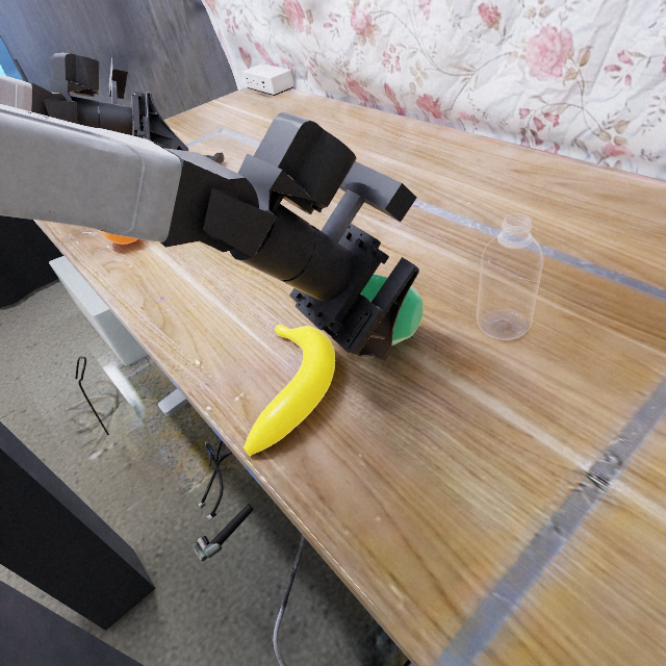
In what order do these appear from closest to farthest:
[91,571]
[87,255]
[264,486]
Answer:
[264,486] → [87,255] → [91,571]

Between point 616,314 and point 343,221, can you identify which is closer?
point 343,221

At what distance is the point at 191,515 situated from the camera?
1397mm

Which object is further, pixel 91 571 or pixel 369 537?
pixel 91 571

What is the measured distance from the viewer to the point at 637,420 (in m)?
0.449

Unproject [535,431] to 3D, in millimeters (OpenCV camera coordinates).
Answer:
(191, 93, 456)

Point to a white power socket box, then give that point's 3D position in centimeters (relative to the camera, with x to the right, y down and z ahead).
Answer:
(258,77), at (-19.6, -67.2, 127.5)

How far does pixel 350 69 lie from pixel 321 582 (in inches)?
47.40

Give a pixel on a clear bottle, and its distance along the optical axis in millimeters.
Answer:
(501, 290), 492 millimeters

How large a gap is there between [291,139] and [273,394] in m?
0.277

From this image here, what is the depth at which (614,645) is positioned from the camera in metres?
0.331

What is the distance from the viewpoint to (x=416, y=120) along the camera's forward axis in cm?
102.3

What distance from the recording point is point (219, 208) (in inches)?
12.75

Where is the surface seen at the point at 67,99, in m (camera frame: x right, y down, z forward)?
(-0.454, -0.399, 0.826)

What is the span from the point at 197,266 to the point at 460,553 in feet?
1.783

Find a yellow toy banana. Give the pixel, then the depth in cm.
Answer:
[265, 436], 46.9 cm

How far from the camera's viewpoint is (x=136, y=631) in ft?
3.923

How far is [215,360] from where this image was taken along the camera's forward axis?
1.923 feet

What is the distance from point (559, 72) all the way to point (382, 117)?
1.320 ft

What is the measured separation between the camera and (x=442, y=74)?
2.929ft
